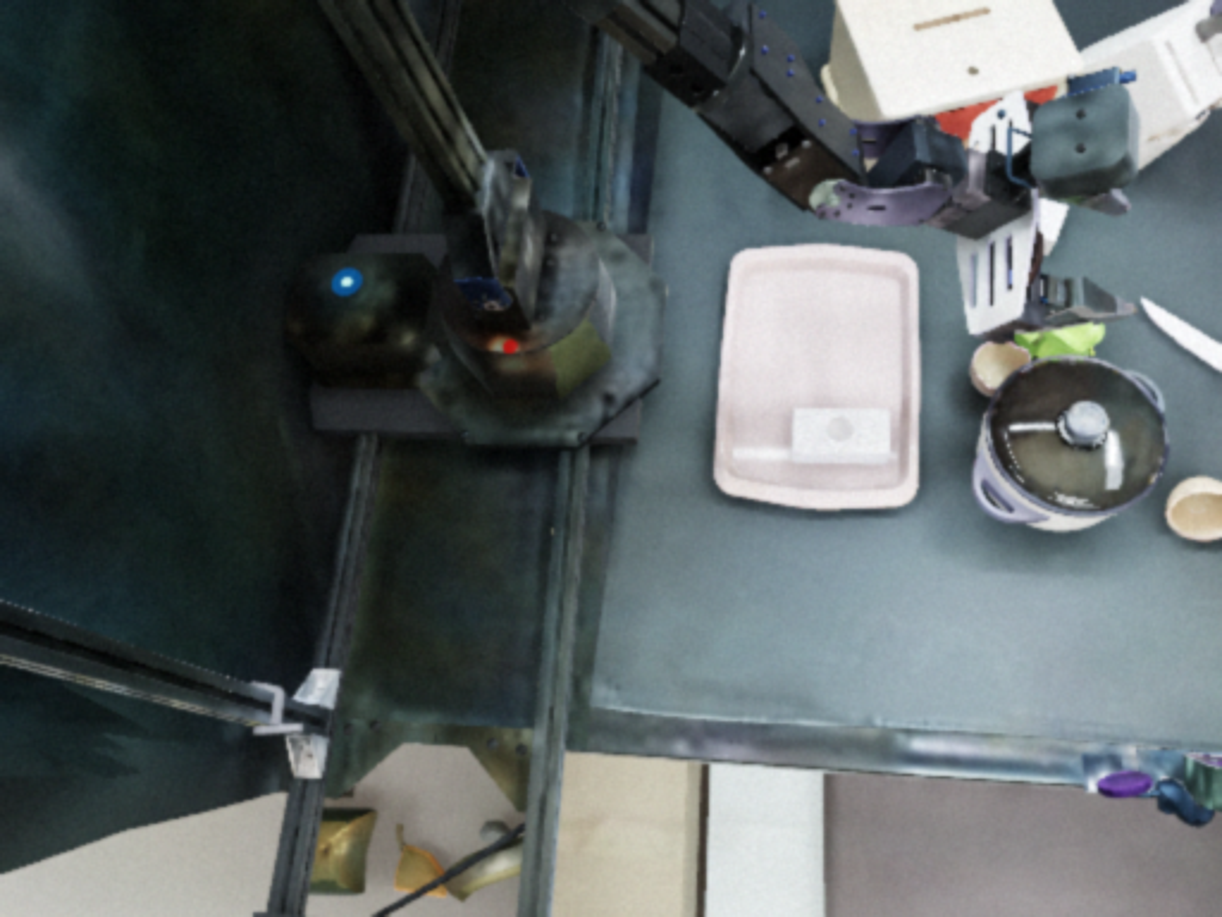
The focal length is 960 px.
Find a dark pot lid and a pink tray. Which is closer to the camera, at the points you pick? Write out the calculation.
Dark pot lid: pixel (1056, 462), depth ≈ 63.8 cm
Pink tray: pixel (815, 330), depth ≈ 77.2 cm
Compare the depths: 63.8 < 77.2
Closer: dark pot lid
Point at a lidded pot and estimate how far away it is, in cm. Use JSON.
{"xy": [1022, 507], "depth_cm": 65.2}
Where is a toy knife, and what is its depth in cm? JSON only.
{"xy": [1194, 337], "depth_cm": 72.4}
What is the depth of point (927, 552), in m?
0.697
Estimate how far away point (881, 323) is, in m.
0.767
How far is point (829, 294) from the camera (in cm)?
78.3
